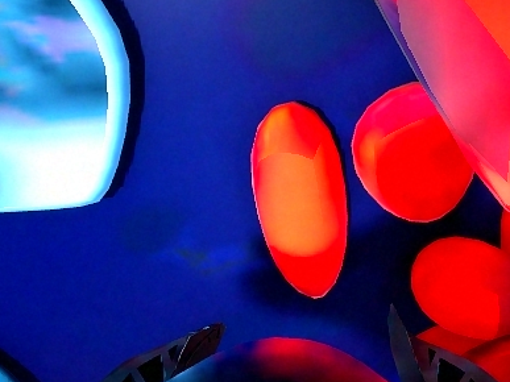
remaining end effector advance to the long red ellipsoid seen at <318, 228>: 0.065 meters
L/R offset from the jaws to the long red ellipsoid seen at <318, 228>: right: 0.006 meters
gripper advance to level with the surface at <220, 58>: 0.074 meters
